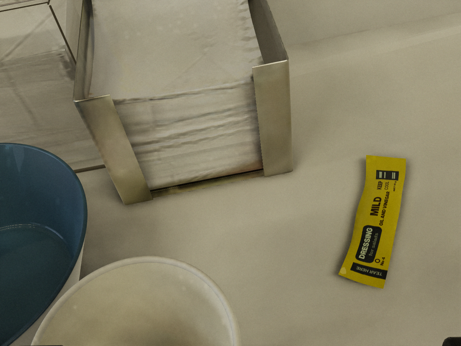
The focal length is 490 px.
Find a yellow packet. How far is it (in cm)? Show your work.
Position in the image: (373, 260)
Edge pixels: (356, 214), (396, 224)
Span in pixels = √((396 − 356)² + (224 − 214)²) = 41 px
Actual span ≈ 2.8 cm
Distance = focal length × actual span ÷ span in pixels = 490 × 2.8 ÷ 41 = 33.5 cm
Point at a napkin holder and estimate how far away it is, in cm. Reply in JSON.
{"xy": [136, 190], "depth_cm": 38.0}
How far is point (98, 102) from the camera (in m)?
0.311
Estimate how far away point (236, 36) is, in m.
0.365
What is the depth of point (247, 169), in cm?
38.7
